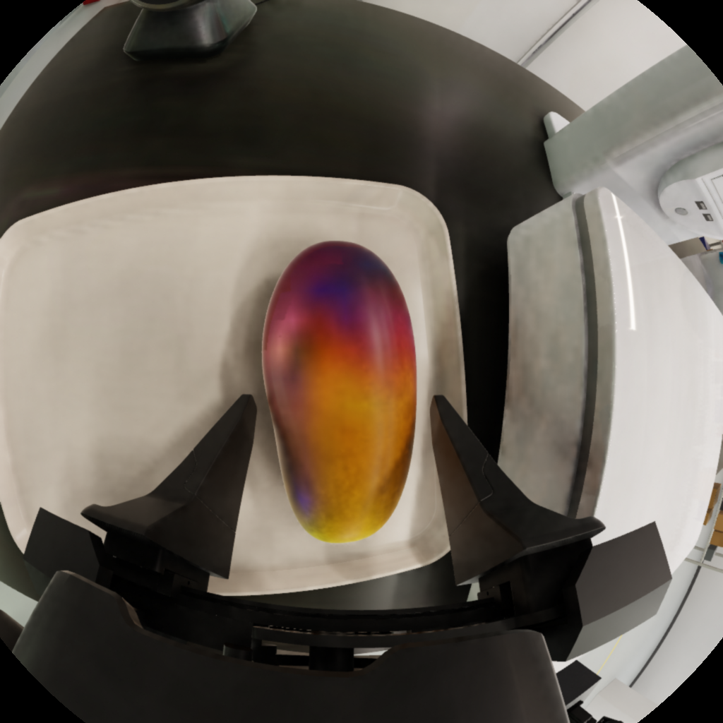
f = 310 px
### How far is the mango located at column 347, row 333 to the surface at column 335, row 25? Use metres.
Estimated: 0.321 m.

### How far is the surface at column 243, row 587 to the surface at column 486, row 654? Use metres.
Estimated: 0.181 m.

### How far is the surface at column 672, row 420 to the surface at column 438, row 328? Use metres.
Estimated: 0.169 m.

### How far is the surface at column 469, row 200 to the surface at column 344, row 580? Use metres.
Estimated: 0.260 m.

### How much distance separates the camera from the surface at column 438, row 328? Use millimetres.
Looks like 178 mm.

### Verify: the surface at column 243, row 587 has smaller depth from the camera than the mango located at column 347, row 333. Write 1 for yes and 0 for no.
0

